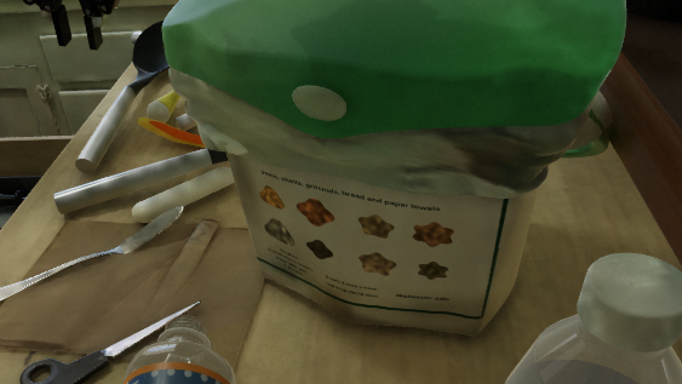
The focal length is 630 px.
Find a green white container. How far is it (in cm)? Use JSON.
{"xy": [399, 127], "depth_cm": 32.9}
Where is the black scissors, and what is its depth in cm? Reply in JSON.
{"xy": [85, 365], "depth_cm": 45.9}
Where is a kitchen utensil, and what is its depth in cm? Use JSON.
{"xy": [149, 51], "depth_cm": 90.3}
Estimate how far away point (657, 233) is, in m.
0.544
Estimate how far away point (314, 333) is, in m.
0.478
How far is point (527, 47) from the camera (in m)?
0.313
